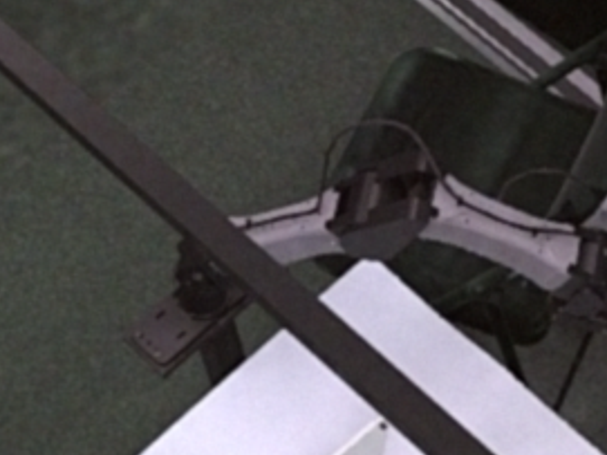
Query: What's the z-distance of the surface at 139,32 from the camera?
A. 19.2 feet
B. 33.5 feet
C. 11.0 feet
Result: C. 11.0 feet
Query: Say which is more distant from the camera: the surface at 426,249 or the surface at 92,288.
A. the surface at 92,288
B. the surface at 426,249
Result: A. the surface at 92,288
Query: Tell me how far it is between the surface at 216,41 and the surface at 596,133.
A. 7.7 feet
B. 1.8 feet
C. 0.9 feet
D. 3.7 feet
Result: D. 3.7 feet
